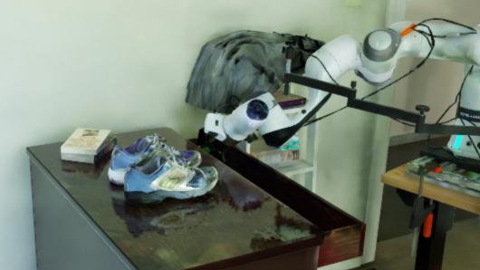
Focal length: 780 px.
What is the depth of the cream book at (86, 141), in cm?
238.1
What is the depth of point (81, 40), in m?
2.431
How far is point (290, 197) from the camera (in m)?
2.309
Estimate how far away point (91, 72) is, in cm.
248.4
